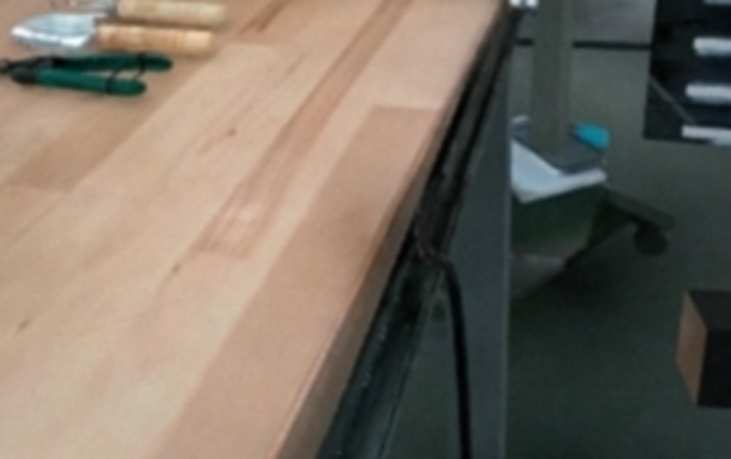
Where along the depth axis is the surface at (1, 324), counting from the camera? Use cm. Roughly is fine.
roughly 43 cm
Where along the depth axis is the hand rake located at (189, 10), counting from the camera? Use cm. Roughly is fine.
roughly 74 cm
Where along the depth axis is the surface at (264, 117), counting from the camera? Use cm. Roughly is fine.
roughly 60 cm
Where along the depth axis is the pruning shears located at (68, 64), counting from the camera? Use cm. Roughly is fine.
roughly 68 cm
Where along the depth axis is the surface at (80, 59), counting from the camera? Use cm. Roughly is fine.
roughly 67 cm
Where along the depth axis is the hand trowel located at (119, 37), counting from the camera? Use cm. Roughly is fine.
roughly 70 cm
